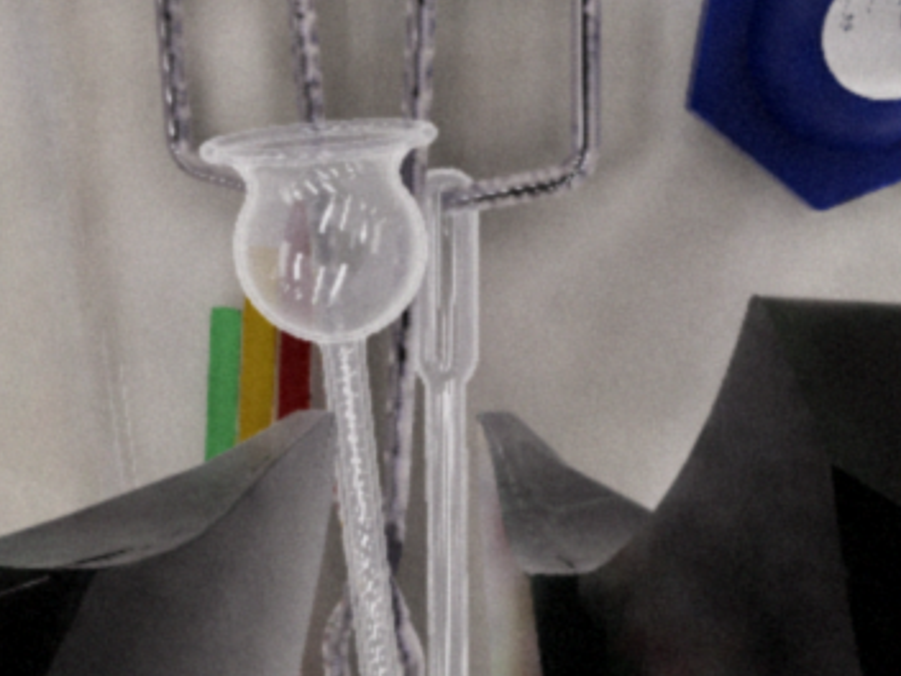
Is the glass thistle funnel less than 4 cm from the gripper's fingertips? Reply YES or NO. YES
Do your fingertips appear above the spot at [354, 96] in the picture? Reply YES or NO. NO
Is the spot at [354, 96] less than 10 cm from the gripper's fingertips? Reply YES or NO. YES
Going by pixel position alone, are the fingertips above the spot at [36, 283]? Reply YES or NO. NO
